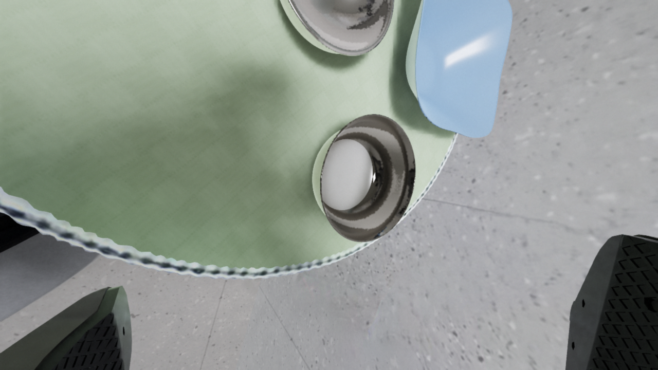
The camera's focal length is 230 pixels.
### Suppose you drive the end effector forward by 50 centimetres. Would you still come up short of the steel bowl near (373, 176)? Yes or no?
no

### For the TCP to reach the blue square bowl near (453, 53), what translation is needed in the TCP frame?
right by 17.4 centimetres; up by 16.6 centimetres; forward by 29.8 centimetres

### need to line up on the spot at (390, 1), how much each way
right by 5.2 centimetres; up by 17.5 centimetres

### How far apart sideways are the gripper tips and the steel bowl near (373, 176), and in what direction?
right by 5.0 centimetres

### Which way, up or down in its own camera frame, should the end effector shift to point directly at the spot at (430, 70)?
up

